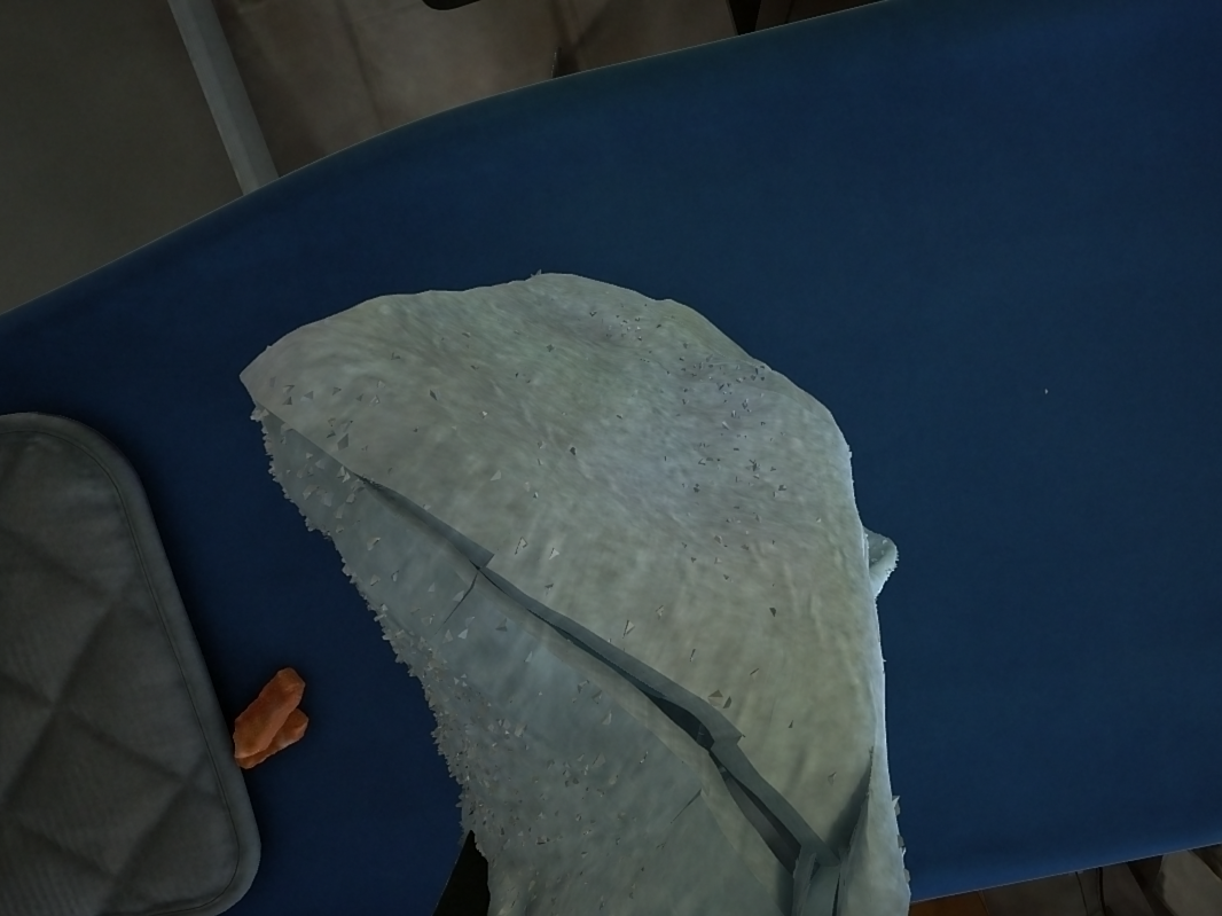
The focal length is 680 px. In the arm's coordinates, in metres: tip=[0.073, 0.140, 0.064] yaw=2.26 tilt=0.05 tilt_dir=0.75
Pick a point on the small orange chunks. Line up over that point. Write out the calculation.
Small orange chunks: pixel (265, 736)
Spot straight below the gripper: (670, 555)
Offset right in the picture ~ -0.151 m
Offset up in the picture ~ -0.064 m
Picture right, in the arm's axes = (cos(yaw), sin(yaw)) = (cos(2.26), sin(2.26)) = (-0.636, 0.772)
Picture up, in the arm's axes = (-sin(yaw), cos(yaw)) = (-0.772, -0.636)
Move = offset right * picture right + offset up * picture up = -0.151 * (-0.636, 0.772) + (-0.064) * (-0.772, -0.636) = (0.145, -0.076) m
New position = tip + move = (0.073, 0.140) + (0.145, -0.076) = (0.218, 0.064) m
Length of the move = sqrt(0.145**2 + (-0.076)**2) = 0.164 m
Already lined up (within 0.02 m)? 0.164 >= 0.02, so no
